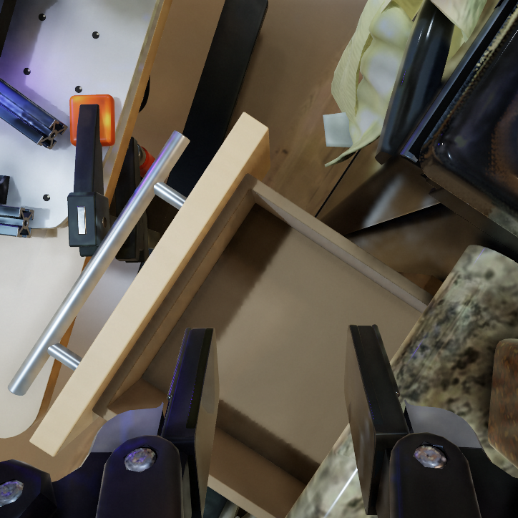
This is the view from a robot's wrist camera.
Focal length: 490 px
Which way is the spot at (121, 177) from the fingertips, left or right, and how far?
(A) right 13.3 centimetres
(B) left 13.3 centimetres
(B)
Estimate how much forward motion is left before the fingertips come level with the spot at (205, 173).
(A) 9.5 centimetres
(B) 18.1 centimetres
(B)
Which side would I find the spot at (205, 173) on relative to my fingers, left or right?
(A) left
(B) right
(A)
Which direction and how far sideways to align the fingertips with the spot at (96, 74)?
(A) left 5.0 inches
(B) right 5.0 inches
(A)
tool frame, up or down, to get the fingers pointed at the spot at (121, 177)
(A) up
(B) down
(B)
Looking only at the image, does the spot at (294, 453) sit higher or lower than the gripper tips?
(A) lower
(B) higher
(A)
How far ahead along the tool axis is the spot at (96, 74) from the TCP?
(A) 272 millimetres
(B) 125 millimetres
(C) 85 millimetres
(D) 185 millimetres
(A)
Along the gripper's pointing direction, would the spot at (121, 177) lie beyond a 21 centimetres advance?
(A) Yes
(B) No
(A)
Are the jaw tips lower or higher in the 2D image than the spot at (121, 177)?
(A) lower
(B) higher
(A)
